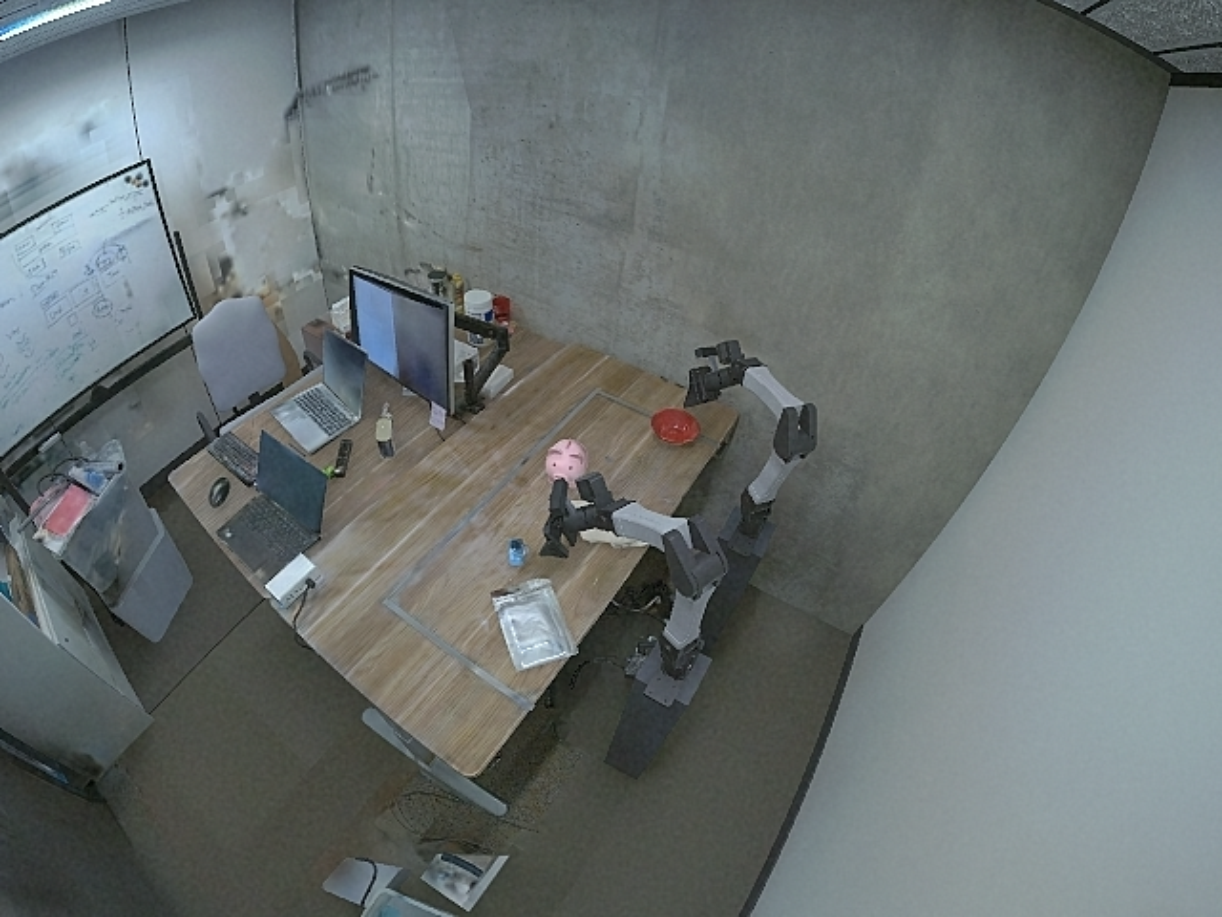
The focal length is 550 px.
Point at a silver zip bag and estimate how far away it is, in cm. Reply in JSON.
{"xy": [547, 631], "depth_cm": 124.9}
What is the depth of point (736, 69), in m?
1.246
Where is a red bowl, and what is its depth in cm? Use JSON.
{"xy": [678, 432], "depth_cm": 182.1}
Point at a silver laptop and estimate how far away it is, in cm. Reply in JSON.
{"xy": [316, 411], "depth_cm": 176.7}
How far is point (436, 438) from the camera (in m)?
1.750
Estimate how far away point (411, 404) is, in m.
1.861
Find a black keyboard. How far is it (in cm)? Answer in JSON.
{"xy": [239, 451], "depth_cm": 157.6}
